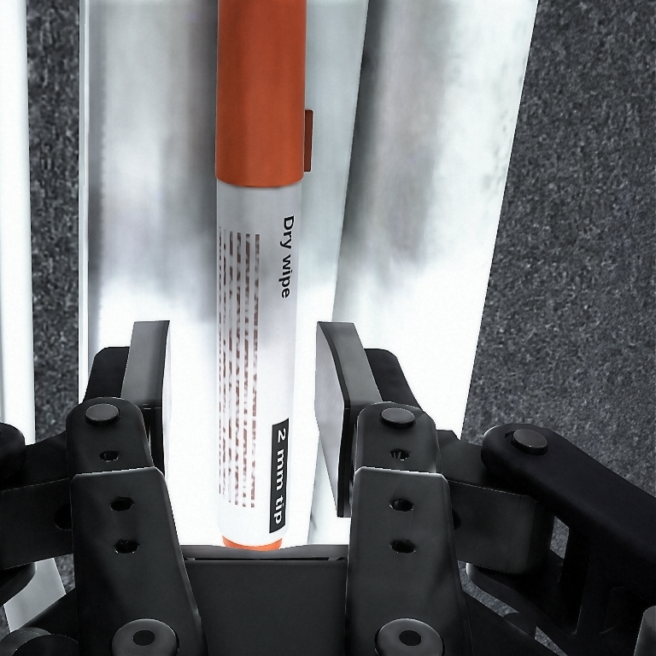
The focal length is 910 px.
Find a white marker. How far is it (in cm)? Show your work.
Location: (249, 471)
Endpoints: (216, 364), (294, 364)
Size in pixels = 294 − 216 = 78 px
True size ≈ 1.8 cm
Distance = focal length × true size / size in pixels = 910 × 1.8 / 78 = 21.0 cm
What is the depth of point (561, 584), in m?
0.135
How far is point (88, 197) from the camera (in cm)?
18.6
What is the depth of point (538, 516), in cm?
13.3
